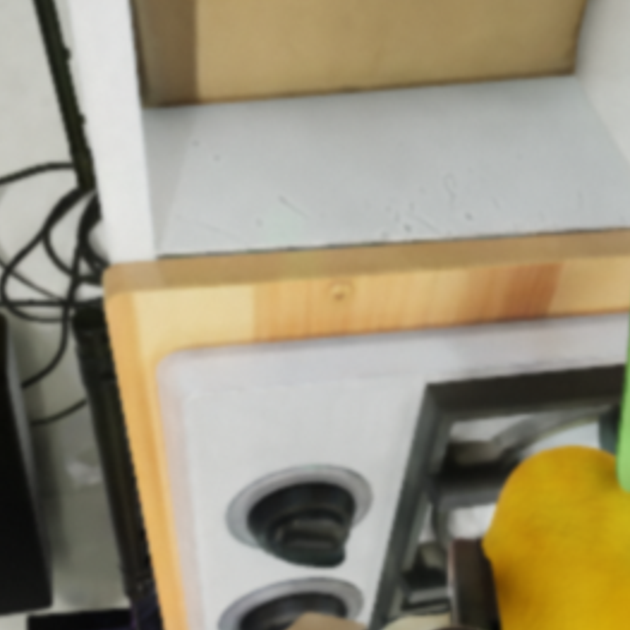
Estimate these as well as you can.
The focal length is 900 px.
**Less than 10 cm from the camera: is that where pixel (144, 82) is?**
No.

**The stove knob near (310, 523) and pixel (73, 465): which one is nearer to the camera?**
The stove knob near (310, 523).

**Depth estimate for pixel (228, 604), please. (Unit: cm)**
Roughly 34.0 cm.

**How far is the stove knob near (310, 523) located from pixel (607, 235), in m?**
Roughly 0.128 m.

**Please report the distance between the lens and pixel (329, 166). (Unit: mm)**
Roughly 279 mm.

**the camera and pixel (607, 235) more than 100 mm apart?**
Yes.

